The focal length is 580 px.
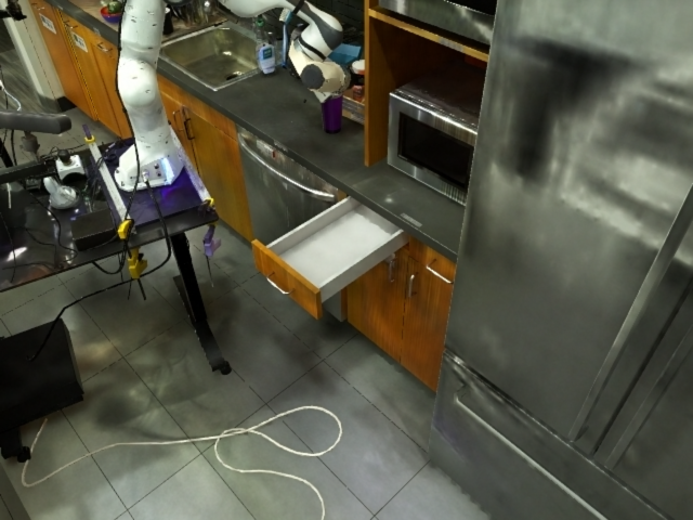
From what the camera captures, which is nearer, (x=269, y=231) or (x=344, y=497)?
(x=344, y=497)

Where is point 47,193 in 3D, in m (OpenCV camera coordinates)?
(-0.993, -0.221, 1.912)

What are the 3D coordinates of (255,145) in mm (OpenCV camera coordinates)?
(-350, -437, 2205)

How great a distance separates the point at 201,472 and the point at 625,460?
142.8 centimetres

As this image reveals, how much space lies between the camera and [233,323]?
8.436 ft

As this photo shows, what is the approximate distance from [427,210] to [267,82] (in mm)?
1016

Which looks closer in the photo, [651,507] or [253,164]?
[651,507]

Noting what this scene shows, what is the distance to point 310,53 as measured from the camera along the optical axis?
1.652 meters

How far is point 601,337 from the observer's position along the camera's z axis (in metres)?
1.143

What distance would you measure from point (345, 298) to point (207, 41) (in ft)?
4.746

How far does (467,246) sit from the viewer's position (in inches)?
51.43

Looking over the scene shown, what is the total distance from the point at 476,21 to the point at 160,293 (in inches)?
76.35

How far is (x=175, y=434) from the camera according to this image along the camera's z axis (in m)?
2.185

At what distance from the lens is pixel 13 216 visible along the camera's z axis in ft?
6.003

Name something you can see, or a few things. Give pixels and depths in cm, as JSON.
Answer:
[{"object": "dish soap bottle", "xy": [264, 53], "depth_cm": 234.6}, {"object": "hand controller", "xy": [70, 194], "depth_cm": 183.4}]

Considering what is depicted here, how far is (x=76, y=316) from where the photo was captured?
2.614 m

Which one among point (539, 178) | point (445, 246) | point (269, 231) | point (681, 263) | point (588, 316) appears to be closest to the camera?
point (681, 263)

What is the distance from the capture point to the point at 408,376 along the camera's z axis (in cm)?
235.5
